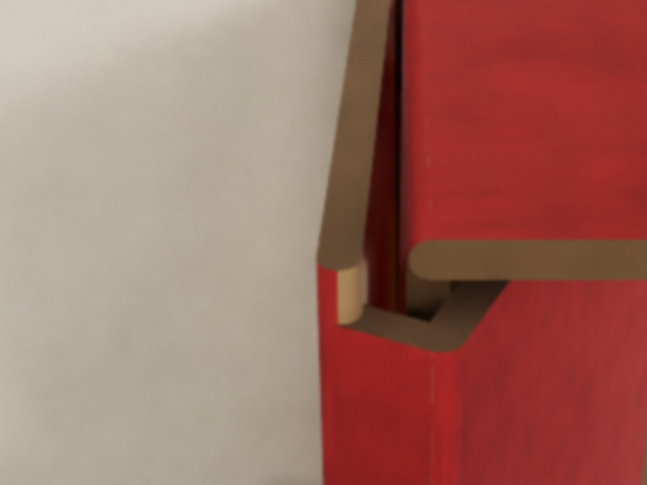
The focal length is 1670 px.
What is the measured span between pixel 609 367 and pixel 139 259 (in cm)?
4.4

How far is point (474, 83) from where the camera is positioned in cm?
10.7

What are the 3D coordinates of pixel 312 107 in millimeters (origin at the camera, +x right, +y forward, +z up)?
(-1, 138, 11)

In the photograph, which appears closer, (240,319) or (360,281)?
(360,281)

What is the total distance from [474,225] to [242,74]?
0.050 metres

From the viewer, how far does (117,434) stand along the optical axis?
0.156 meters

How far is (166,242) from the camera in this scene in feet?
0.475

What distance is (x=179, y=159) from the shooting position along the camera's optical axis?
14.1cm

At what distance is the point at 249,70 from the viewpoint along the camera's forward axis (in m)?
0.136

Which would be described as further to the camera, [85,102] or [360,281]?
[85,102]

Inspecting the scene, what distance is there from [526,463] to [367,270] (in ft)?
0.064

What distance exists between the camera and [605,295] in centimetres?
11.9

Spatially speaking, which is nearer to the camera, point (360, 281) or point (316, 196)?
point (360, 281)

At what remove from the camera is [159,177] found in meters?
0.142

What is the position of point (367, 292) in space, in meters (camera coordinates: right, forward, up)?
(0.003, 0.098, -0.003)

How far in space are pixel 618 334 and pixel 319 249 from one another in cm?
4.1

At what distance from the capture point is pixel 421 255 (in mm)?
89

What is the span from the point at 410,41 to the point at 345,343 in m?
0.030

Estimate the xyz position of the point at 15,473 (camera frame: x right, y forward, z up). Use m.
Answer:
(-0.029, 0.159, -0.022)

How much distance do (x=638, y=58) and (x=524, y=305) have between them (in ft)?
0.070

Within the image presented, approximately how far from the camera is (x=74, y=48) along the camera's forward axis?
13.6 centimetres
